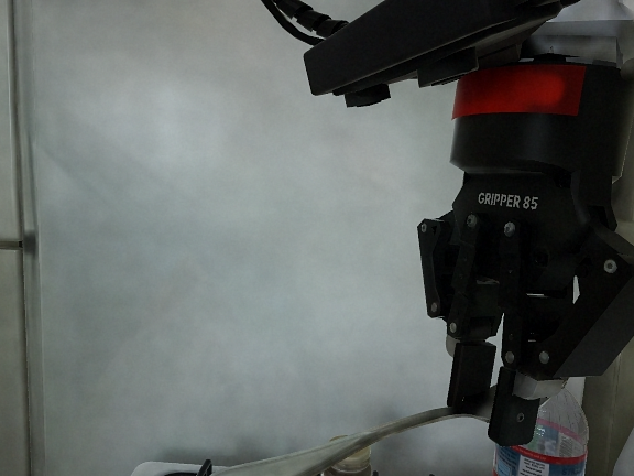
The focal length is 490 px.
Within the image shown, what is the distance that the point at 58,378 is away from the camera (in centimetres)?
56.9

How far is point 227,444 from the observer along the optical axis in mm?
581

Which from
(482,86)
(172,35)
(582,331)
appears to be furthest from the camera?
(172,35)

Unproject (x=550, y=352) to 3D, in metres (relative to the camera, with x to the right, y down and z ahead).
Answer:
(0.095, 0.047, 0.202)

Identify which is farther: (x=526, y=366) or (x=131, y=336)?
(x=131, y=336)

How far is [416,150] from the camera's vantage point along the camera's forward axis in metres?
0.535

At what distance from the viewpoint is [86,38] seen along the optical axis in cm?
51.7

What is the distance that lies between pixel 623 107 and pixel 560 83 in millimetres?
31

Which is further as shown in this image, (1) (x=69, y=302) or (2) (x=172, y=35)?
(1) (x=69, y=302)

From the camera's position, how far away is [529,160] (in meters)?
0.203

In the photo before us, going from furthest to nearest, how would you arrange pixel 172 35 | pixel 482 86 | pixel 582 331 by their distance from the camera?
1. pixel 172 35
2. pixel 482 86
3. pixel 582 331

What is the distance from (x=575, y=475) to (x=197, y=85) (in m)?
0.493

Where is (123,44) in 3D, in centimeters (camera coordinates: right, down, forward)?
(-20.9, -20.9, 51.8)

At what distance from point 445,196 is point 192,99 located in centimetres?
29.8

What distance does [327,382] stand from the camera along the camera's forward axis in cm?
57.0

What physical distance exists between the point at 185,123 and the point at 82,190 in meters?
0.140

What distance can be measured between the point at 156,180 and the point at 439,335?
36.6cm

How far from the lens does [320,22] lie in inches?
12.46

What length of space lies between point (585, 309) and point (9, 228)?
1.891 ft

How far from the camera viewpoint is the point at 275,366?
0.568 m

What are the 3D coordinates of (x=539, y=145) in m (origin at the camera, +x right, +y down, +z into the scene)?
(0.091, -0.037, 0.201)

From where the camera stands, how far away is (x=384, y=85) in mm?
231

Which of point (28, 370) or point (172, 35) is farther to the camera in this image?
point (28, 370)
